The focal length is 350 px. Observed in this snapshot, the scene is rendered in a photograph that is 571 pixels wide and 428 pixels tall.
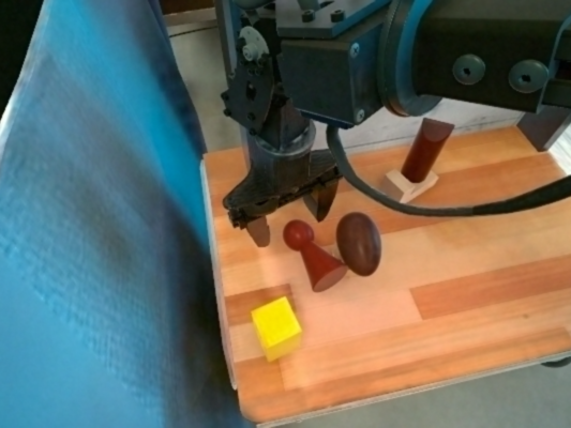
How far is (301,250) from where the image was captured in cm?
33.4

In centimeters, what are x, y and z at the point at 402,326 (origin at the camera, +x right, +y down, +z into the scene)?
(10.3, 10.0, 31.9)

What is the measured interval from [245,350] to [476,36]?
0.280 meters

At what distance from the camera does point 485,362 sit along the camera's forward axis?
1.000ft

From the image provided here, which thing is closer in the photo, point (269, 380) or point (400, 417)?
point (269, 380)

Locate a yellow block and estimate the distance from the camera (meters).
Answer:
[281,332], 0.257 meters

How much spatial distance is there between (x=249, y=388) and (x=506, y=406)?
2.405ft

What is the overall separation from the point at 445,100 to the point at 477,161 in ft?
0.287

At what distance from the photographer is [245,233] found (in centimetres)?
36.7

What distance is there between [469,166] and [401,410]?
58.3 cm

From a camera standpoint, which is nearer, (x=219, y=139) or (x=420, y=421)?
(x=420, y=421)

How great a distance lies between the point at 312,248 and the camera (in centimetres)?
32.8

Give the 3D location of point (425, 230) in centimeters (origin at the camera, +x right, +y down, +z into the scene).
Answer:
(14.4, 1.7, 37.1)

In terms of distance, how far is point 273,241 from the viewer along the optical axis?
363 millimetres

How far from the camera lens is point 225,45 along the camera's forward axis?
45.54 inches

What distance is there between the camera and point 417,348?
310mm

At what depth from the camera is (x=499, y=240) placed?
0.366m

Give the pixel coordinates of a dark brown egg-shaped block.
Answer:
(351, 241)

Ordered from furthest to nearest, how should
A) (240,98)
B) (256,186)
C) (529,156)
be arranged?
(529,156)
(256,186)
(240,98)
